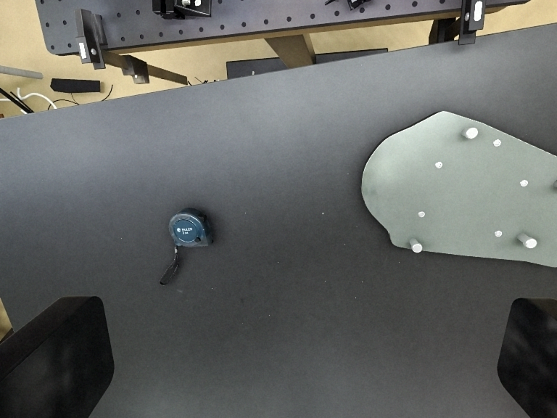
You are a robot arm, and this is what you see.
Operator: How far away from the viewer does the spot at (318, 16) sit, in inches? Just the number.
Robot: 14.4
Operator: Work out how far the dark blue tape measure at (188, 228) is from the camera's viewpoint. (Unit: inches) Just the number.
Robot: 18.1
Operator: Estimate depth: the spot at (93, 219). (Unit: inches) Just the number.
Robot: 20.9
